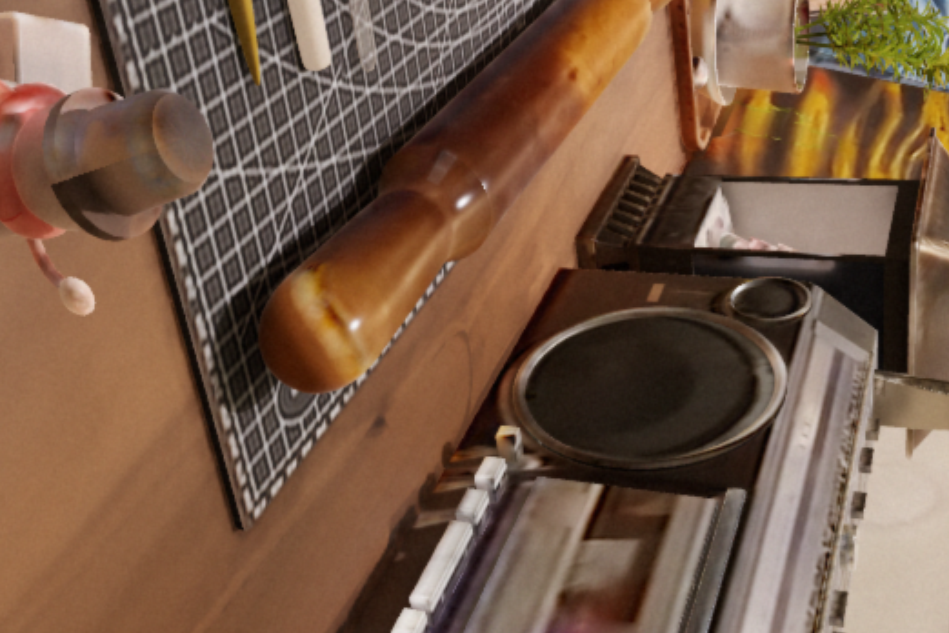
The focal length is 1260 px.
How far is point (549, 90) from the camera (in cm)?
46.9
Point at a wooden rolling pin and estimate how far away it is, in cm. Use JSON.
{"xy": [551, 55], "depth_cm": 48.8}
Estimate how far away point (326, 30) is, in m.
0.388
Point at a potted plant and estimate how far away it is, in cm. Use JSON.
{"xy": [744, 30], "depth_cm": 81.0}
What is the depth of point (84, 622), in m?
0.303
